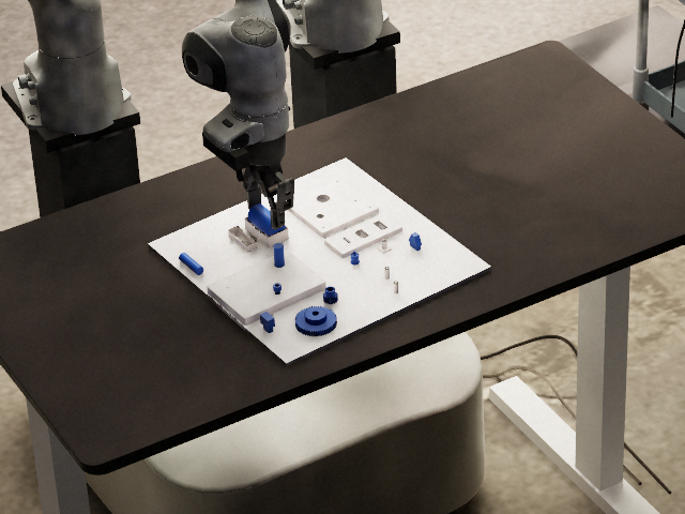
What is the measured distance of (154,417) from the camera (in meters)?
3.677

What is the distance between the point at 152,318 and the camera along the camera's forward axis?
3865mm

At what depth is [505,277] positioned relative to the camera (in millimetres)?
3914

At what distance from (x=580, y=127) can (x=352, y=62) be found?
446 mm

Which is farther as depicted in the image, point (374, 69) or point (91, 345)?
point (374, 69)

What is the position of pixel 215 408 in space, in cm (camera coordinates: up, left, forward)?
(-21.9, 18.3, 368.7)

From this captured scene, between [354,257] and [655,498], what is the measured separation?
100.6cm

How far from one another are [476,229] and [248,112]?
1.423ft

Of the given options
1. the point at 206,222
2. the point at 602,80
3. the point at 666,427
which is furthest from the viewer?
the point at 666,427

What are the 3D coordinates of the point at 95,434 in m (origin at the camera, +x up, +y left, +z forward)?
(-0.253, 0.353, 3.651)

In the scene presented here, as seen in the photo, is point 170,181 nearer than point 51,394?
No

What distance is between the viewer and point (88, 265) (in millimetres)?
3982

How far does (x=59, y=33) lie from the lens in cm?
415.4

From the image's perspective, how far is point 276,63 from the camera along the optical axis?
12.457ft

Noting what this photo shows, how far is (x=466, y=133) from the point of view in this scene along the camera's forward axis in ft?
13.913

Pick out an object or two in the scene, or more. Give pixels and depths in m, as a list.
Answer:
- large blue cylinder (260, 217): 3.990 m
- large blue round gear (316, 315): 3.824 m

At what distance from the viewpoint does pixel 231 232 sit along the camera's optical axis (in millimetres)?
4004

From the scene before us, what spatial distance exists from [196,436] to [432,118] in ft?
2.827
